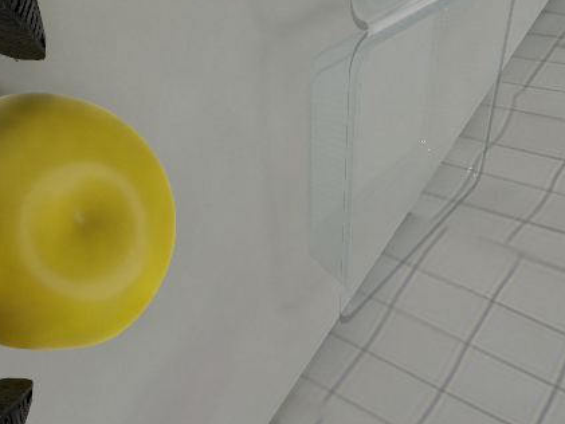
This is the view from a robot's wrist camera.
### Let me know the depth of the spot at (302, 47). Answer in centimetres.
34.2

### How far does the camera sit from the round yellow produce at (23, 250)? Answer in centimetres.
14.9

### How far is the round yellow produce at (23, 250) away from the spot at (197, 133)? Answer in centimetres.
15.4

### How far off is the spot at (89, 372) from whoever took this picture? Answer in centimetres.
28.1

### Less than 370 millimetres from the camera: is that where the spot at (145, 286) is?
Yes.

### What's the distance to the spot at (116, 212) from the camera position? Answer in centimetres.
16.6

